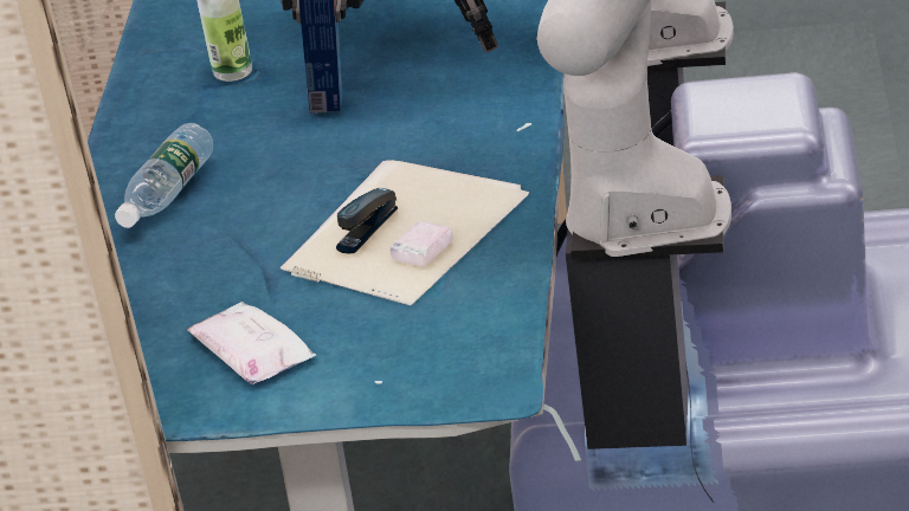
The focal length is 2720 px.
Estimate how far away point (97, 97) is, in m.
4.887
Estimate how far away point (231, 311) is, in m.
3.618
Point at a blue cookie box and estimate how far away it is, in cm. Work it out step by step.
Position in the image: (324, 56)
Edge pixels: (304, 57), (339, 54)
Apparent size = sqrt((339 - 304)^2 + (57 - 54)^2) = 35 px
Actual size ≈ 5.3 cm
Depth = focal length * actual size / apparent size = 2720 * 5.3 / 35 = 411.9 cm
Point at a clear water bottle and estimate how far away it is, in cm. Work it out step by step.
Position in the image: (150, 192)
Edge pixels: (151, 155), (184, 185)
Apparent size = sqrt((184 - 151)^2 + (185 - 155)^2) = 45 px
Actual size ≈ 6.4 cm
Depth = focal length * actual size / apparent size = 2720 * 6.4 / 45 = 386.8 cm
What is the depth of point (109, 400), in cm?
335.4
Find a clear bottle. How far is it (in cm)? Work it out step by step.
Position in the image: (236, 65)
Edge pixels: (206, 42), (246, 34)
Apparent size = sqrt((246 - 206)^2 + (42 - 34)^2) = 41 px
Actual size ≈ 6.2 cm
Depth = focal length * actual size / apparent size = 2720 * 6.2 / 41 = 411.3 cm
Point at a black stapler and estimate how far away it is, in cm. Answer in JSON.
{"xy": [367, 218], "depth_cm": 373.4}
